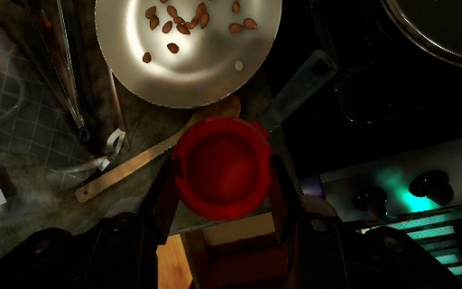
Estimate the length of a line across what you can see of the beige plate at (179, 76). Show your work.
Physical span: about 23.1 cm
Edges: (102, 54), (267, 54)
Span in pixels = 267 - 102 = 165 px
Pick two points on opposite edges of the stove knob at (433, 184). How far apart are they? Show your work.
Physical span: about 4.2 cm
Edges: (428, 198), (439, 169)
Span in pixels = sqrt((439 - 428)^2 + (198 - 169)^2) = 31 px
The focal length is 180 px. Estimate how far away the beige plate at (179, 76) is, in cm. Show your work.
Depth = focal length * physical span / span in pixels = 180 * 23.1 / 165 = 25.2 cm
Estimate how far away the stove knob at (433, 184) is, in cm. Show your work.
Depth = focal length * physical span / span in pixels = 180 * 4.2 / 31 = 24.4 cm
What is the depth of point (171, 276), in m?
1.260
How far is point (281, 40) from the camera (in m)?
0.241
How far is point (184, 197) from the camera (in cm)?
8.6
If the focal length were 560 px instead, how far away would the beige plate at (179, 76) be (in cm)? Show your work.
Depth = focal length * physical span / span in pixels = 560 * 23.1 / 165 = 78.4 cm
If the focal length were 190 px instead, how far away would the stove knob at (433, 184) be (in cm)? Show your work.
Depth = focal length * physical span / span in pixels = 190 * 4.2 / 31 = 25.7 cm
